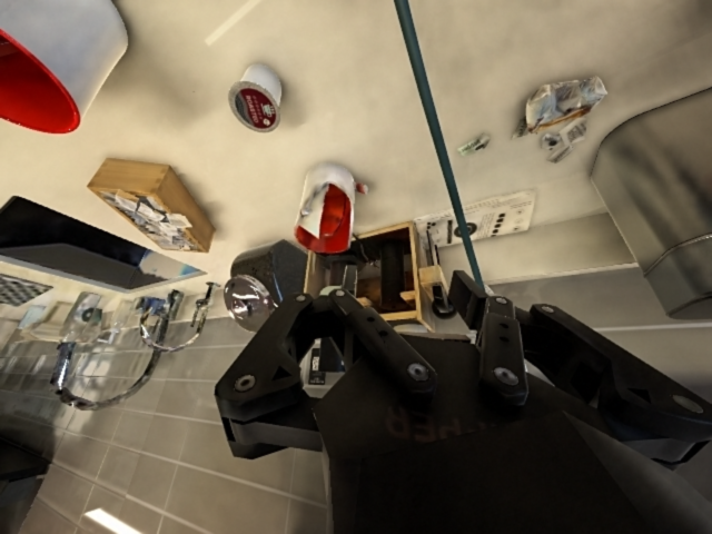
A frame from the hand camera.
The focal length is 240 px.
**Question:** Find the depth of the cable @ (x=414, y=46). In cm, please. Spell it out.
**Answer:** seventeen centimetres

**Question:** what is distance of the spot at (x=290, y=407) to the camera
In cm, please. Spell it out.
**Answer:** seven centimetres

**Question:** delta depth the checkered panel @ (x=9, y=290) vs the black cylinder @ (x=394, y=248)? In cm, please. Spell it out.
**Answer:** thirty-six centimetres

**Question:** Camera-wise, the spot at (x=699, y=203) or the spot at (x=484, y=270), which is closer?
**Answer:** the spot at (x=699, y=203)

